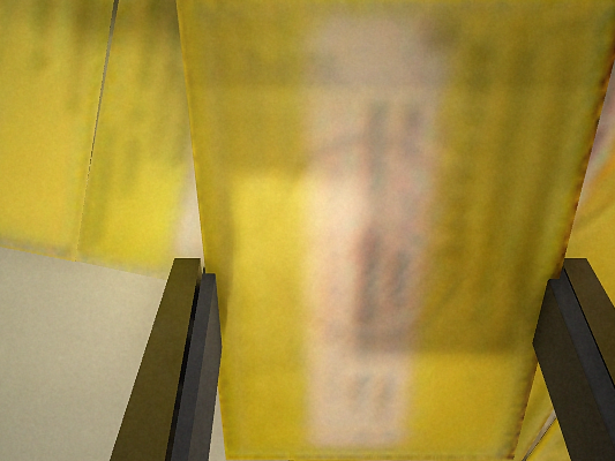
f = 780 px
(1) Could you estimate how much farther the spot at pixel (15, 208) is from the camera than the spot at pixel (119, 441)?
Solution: The gap is 1.9 inches.
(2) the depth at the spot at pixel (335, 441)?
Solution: Its depth is about 5.7 inches.
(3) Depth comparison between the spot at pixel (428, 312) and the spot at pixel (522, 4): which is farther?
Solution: The spot at pixel (428, 312) is the more distant one.
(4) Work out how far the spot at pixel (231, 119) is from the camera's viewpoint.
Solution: 4.1 inches.
